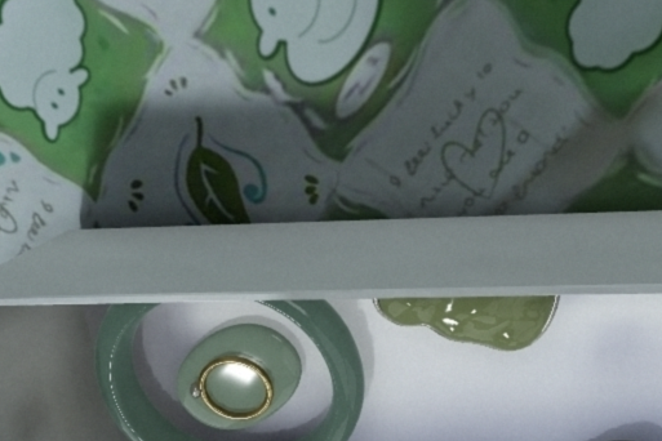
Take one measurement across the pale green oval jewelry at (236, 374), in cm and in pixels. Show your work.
Actual size: about 2.8 cm
Opposite edges: (202, 340), (274, 412)
Size in pixels = sqrt((274 - 202)^2 + (412 - 340)^2) = 102 px
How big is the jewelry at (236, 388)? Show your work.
Actual size: about 2.0 cm
Opposite edges: (205, 366), (266, 410)
Size in pixels = sqrt((266 - 205)^2 + (410 - 366)^2) = 75 px
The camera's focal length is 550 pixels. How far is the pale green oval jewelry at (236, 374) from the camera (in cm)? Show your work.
Depth = focal length * actual size / size in pixels = 550 * 2.8 / 102 = 15.1 cm
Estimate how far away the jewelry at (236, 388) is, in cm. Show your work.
Depth = focal length * actual size / size in pixels = 550 * 2.0 / 75 = 14.7 cm
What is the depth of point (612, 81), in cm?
12.2
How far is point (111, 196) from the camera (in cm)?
14.5
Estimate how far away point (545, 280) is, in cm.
9.5
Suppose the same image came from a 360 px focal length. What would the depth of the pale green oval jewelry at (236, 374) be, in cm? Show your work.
Depth = focal length * actual size / size in pixels = 360 * 2.8 / 102 = 9.9 cm
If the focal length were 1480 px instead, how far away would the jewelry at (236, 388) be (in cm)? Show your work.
Depth = focal length * actual size / size in pixels = 1480 * 2.0 / 75 = 39.5 cm
